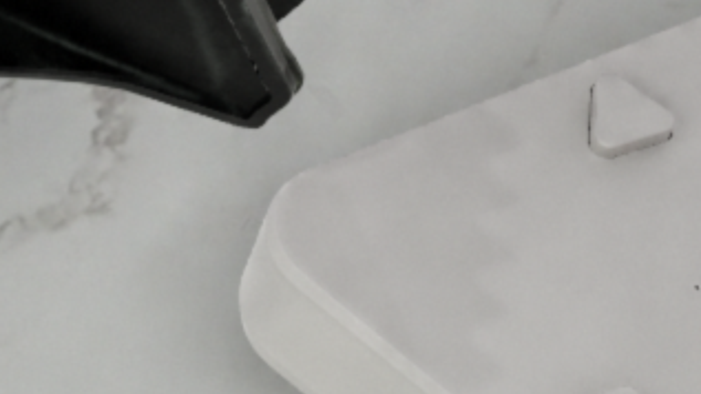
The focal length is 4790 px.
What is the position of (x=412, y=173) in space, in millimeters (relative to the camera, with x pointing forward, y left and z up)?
(828, -11, 4)

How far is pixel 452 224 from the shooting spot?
32.41 inches

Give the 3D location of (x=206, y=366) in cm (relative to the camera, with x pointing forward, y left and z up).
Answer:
(86.3, 2.6, -3.0)

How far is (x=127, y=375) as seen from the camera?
0.86 meters

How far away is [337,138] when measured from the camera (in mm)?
891

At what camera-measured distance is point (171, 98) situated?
0.79 metres

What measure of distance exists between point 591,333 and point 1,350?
0.12 m

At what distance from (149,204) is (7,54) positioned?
119mm

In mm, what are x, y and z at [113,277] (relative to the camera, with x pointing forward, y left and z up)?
(874, 43, -15)

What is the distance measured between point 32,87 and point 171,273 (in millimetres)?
50

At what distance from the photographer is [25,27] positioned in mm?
773

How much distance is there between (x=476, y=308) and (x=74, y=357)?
8.8 centimetres

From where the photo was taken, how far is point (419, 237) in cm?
82.1

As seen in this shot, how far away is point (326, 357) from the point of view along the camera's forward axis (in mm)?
820

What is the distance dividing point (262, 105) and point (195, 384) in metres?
0.09

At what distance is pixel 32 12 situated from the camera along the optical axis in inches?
30.45

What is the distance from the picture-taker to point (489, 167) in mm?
831
